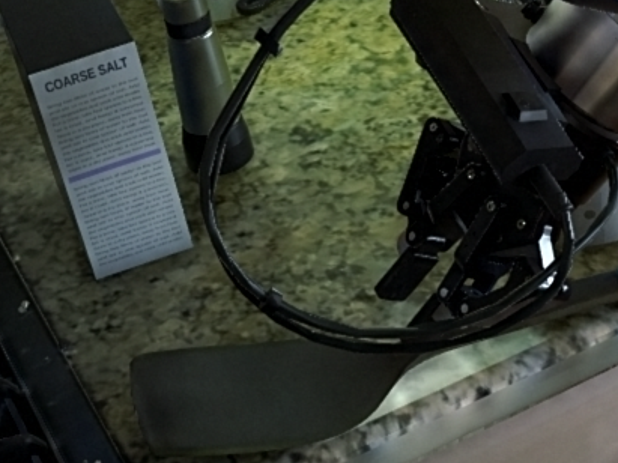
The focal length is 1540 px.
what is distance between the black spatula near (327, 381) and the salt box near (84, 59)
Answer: 24.9 centimeters
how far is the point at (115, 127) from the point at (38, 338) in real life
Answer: 14.4 centimeters
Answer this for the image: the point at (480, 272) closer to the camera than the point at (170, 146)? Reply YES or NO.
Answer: YES
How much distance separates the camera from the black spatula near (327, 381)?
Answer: 91.6 centimeters
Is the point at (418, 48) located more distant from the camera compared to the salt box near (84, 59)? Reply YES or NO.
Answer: NO
